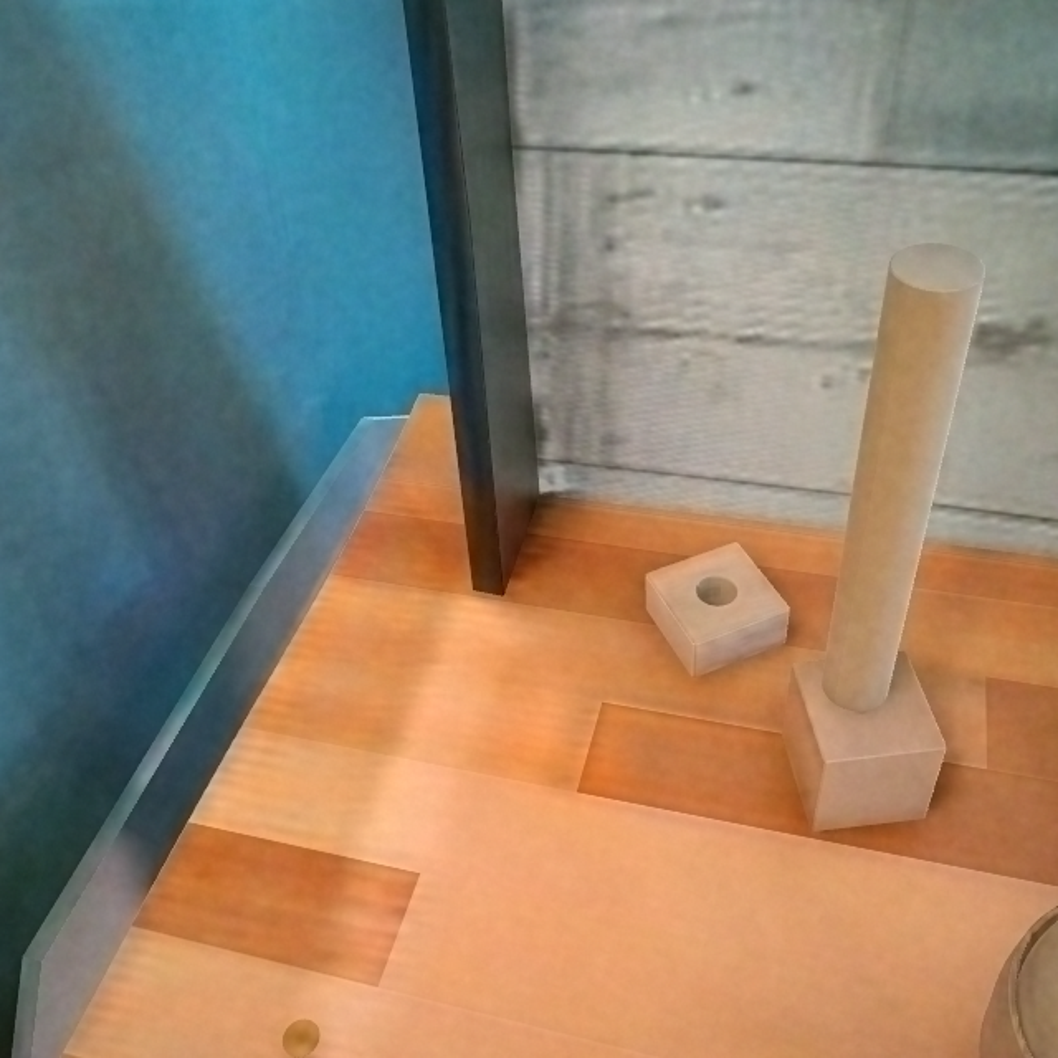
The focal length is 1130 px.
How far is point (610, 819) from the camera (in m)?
0.282
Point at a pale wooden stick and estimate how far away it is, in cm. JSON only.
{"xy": [918, 311], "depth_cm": 18.7}
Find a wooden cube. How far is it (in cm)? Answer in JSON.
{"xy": [862, 777], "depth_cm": 26.0}
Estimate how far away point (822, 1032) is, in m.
0.241
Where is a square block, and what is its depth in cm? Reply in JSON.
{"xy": [723, 600], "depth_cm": 32.4}
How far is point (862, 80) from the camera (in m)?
0.256
